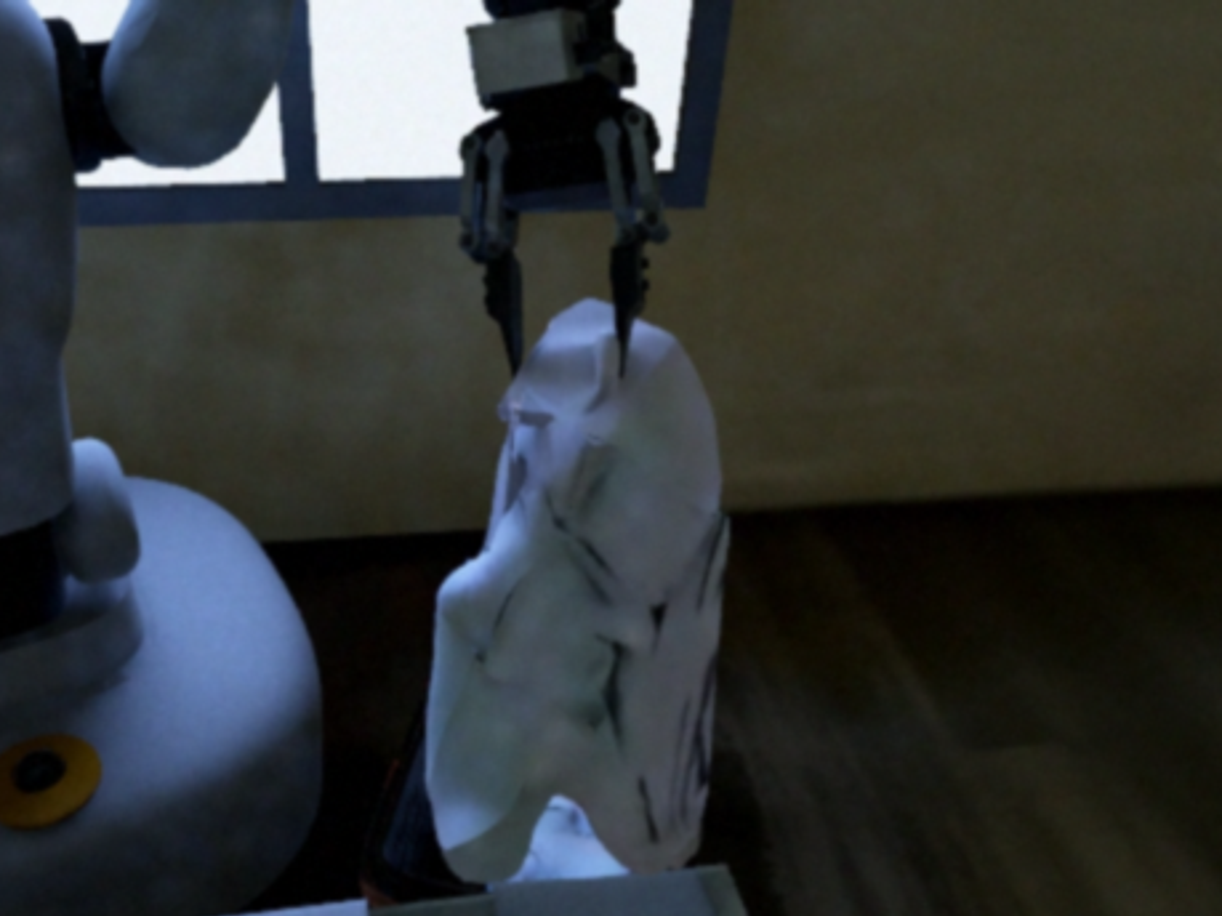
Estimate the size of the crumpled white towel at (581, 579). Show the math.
Physical size ≈ 24.2 cm
Edge pixels: (563, 795), (605, 303)
Size in the image = sqrt((605 - 563)^2 + (795 - 303)^2) = 494 px
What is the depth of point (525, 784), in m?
0.555
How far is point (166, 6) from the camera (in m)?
0.742
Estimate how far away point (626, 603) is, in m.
0.510
